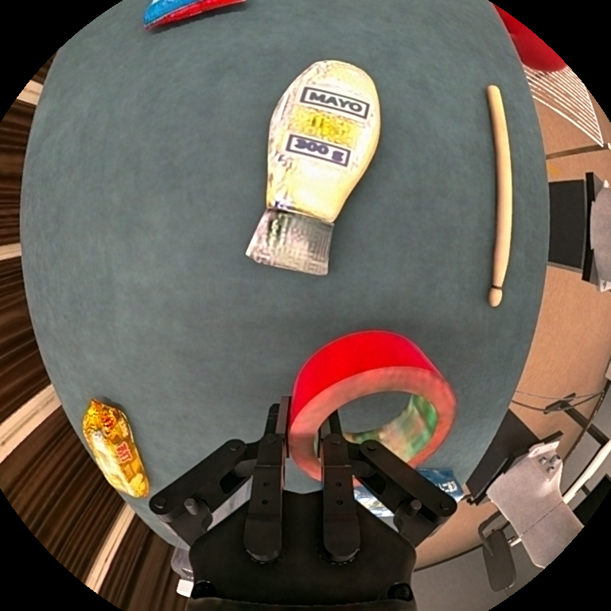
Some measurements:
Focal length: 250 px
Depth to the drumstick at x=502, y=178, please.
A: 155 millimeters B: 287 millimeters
A
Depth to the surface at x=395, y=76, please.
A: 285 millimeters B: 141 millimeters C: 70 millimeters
B
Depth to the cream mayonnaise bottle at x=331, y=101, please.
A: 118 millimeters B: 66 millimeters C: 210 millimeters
A
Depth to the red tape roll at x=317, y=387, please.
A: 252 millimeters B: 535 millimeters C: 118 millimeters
C
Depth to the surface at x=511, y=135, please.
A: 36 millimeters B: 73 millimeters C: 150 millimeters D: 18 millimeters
C
